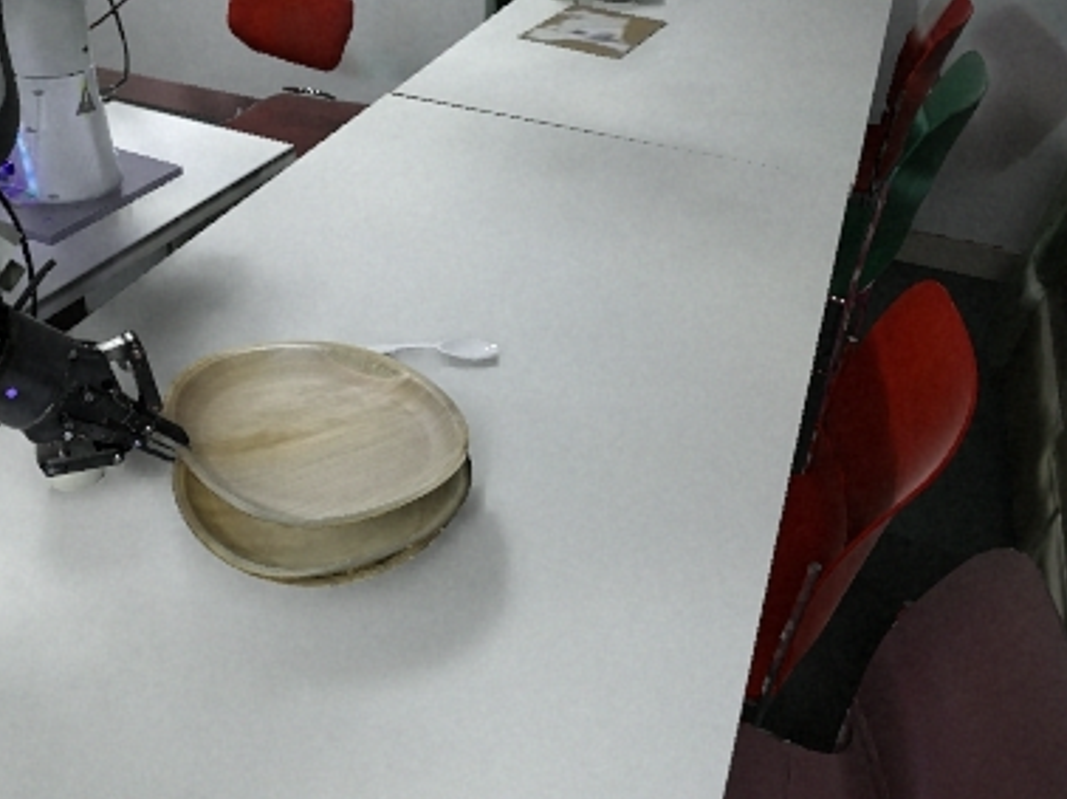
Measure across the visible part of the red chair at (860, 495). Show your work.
Actual size ~ 51.1 cm
Endpoints: (780, 688), (946, 290)
Size in the image = sqrt((946 - 780)**2 + (688 - 290)**2) = 431 px
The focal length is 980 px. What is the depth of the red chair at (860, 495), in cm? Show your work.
Distance from the camera = focal length * actual size / size in the image = 980 * 51.1 / 431 = 116.2 cm
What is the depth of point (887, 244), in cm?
178.7
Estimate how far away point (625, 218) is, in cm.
131.2
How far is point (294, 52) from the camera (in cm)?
216.2
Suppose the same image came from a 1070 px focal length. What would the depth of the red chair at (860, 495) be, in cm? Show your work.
Distance from the camera = focal length * actual size / size in the image = 1070 * 51.1 / 431 = 126.9 cm
